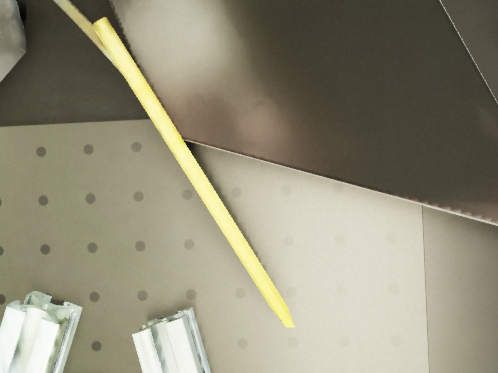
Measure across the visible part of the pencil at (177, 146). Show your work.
Actual size ≈ 16.7 cm
Edges: (98, 20), (290, 326)
Size in pixels = √((290 − 98)² + (326 − 20)²) = 361 px
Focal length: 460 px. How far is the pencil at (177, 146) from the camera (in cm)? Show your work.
Distance from the camera = focal length × actual size ÷ size in pixels = 460 × 16.7 ÷ 361 = 21.3 cm
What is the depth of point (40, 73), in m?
0.251
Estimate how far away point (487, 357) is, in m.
0.235
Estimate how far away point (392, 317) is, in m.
0.226
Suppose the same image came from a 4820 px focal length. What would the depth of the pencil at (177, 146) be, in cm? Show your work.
Distance from the camera = focal length × actual size ÷ size in pixels = 4820 × 16.7 ÷ 361 = 223.0 cm
